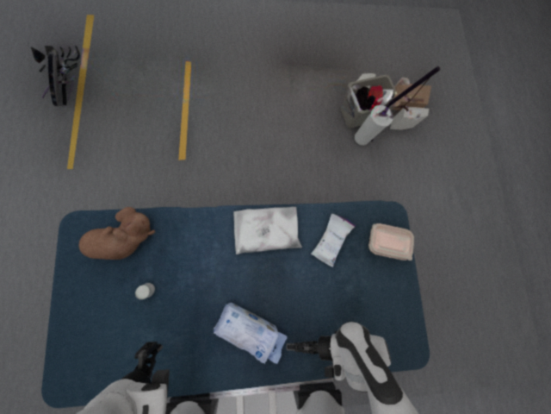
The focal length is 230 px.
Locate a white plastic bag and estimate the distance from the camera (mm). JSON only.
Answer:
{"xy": [260, 229], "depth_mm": 956}

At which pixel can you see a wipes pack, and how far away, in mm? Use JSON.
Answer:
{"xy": [262, 341], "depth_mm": 825}

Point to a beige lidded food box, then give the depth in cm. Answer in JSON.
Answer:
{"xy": [393, 236], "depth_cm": 96.2}

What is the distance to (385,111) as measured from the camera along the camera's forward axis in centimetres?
162.2

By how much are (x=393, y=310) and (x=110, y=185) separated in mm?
1987

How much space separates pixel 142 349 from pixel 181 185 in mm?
1373

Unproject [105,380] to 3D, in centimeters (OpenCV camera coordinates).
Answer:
(-63.0, 64.3, 85.5)

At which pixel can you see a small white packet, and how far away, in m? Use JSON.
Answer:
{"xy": [336, 239], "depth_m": 0.978}

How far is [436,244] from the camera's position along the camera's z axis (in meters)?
1.815

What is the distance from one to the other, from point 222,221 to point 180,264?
0.244 m

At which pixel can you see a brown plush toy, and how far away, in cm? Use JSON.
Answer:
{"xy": [106, 240], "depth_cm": 84.0}

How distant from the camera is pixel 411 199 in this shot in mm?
1868

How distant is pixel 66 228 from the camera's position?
0.940 metres

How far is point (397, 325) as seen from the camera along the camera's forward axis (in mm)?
964

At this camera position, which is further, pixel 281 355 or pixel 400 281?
pixel 400 281

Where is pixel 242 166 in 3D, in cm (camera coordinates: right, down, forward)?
(-26.4, -32.9, 181.4)

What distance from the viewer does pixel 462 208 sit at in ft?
6.196

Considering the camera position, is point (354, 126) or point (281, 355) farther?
point (354, 126)

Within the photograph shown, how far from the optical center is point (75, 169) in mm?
1717

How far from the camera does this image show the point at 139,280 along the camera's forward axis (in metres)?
0.925

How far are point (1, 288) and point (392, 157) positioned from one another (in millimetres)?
3007
